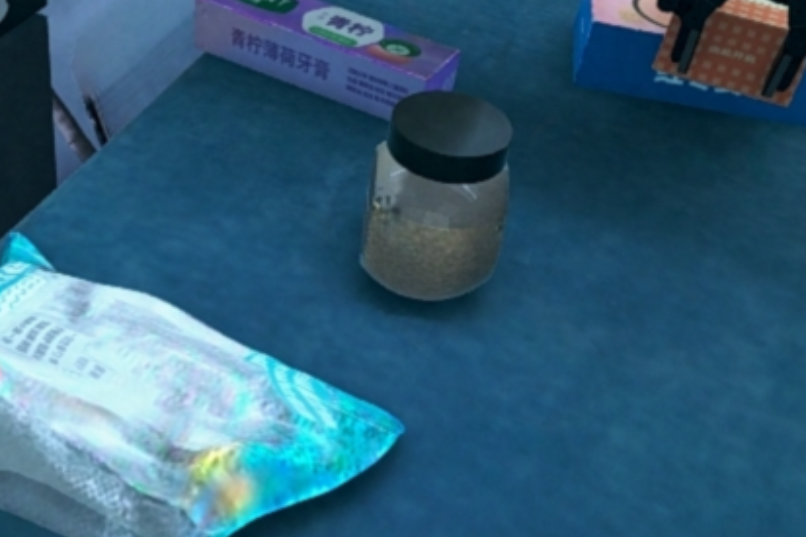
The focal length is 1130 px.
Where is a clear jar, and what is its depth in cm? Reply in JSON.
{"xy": [443, 243], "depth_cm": 59.2}
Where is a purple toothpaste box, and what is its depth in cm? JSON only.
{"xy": [313, 32], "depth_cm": 77.5}
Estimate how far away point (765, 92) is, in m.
0.714
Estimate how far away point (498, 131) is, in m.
0.592
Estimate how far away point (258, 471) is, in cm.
49.1
